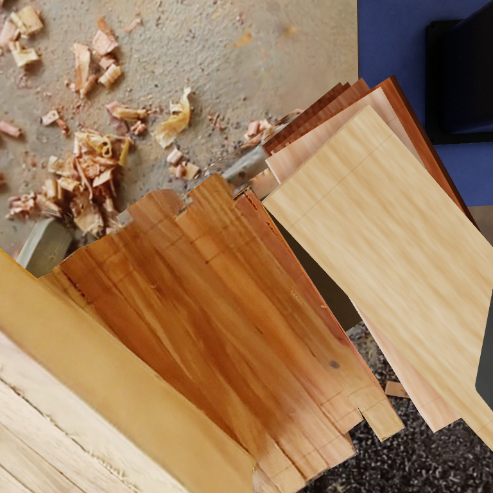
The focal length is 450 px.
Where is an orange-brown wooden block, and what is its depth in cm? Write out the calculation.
Position in the image: (151, 223)
Endpoints: (141, 198), (319, 477)
Size in the image = √((319 − 141)² + (477 − 198)²) = 331 px
Real size ≈ 23.8 cm
Depth = focal length × real size ÷ size in the image = 450 × 23.8 ÷ 331 = 32.4 cm
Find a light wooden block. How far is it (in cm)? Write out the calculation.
Position in the image: (402, 264)
Endpoints: (376, 326), (479, 231)
Size in the image = √((479 − 376)² + (326 − 231)²) = 140 px
Real size ≈ 7.4 cm
Depth = focal length × real size ÷ size in the image = 450 × 7.4 ÷ 140 = 23.8 cm
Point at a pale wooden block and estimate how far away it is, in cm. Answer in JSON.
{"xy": [56, 441], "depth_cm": 25.0}
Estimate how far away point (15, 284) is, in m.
0.291
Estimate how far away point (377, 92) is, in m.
0.251
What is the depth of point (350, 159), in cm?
23.5
